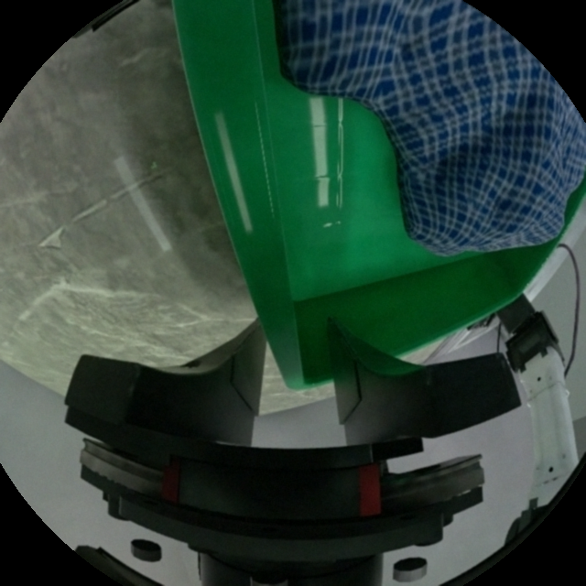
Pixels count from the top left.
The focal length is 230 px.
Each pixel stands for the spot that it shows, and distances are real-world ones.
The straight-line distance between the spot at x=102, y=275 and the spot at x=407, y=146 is eighteen centimetres.
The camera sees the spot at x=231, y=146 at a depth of three centimetres.
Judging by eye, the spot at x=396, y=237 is fourteen centimetres from the camera.
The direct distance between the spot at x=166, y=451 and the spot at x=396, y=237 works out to sixteen centimetres.
